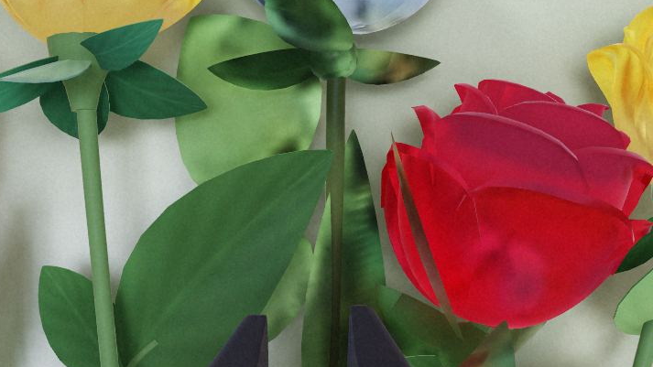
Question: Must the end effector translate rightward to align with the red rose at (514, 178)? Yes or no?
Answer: Yes

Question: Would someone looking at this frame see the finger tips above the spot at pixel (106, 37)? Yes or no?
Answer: No

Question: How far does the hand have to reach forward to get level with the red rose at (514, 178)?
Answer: Approximately 34mm

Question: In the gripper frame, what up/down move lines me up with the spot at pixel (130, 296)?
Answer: 22mm down

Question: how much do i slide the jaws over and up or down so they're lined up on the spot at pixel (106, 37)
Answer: 38mm to the left, 31mm up

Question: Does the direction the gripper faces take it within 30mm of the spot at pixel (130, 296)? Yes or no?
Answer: No

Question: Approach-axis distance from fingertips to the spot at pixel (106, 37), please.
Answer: Approximately 45mm

